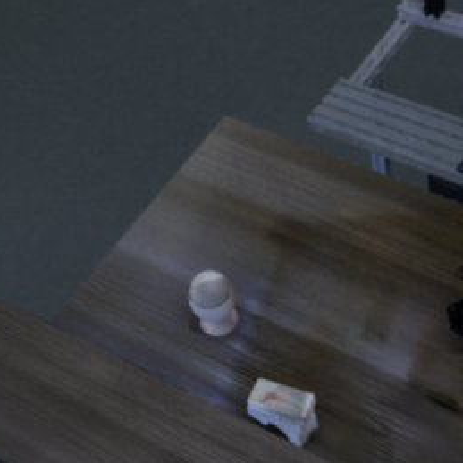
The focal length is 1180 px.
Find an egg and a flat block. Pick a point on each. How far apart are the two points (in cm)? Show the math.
Egg: pixel (210, 288), depth: about 122.3 cm
Flat block: pixel (292, 399), depth: about 114.0 cm
Difference across the image: about 12.9 cm
Depth difference = 122.3 - 114.0 = 8.3 cm
Distance = sqrt(difference across the image^2 + depth difference^2) = sqrt(12.9^2 + 8.3^2) = 15.3 cm
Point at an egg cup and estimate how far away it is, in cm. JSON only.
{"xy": [226, 320], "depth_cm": 127.4}
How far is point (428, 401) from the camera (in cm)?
117.5
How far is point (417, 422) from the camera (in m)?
1.16
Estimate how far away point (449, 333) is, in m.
1.22
